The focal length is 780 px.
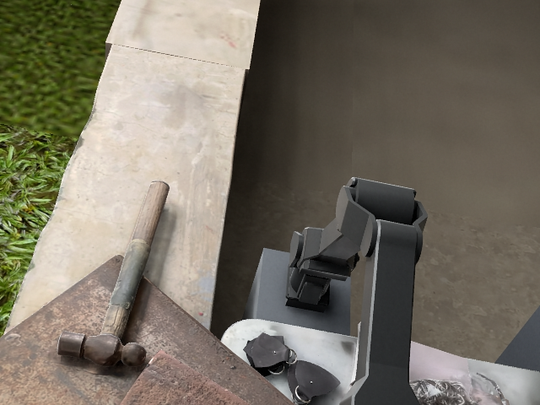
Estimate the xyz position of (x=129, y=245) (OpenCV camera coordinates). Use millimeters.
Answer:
(-197, 61, 1090)

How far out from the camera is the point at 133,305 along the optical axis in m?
1.051

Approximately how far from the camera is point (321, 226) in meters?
2.271

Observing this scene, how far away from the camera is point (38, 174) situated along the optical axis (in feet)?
7.958

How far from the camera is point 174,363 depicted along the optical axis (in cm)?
97.5

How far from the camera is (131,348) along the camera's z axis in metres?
0.971

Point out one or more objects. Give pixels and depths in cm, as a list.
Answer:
- hammer (104, 344): 96.8 cm

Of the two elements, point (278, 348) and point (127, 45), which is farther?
point (127, 45)

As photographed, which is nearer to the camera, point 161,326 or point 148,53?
point 161,326

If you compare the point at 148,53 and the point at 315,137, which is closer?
the point at 148,53

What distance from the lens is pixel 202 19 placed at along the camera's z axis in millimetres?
1543

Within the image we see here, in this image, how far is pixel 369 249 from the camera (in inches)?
28.23

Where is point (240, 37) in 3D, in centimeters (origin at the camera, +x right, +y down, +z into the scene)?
(-5.9, -32.4, 152.4)

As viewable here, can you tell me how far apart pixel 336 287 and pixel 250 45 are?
56.0cm

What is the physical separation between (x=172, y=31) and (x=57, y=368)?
758mm

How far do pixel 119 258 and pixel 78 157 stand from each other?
22.5 centimetres

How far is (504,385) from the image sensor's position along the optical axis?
112.4cm

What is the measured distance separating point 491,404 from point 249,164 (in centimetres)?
142.1
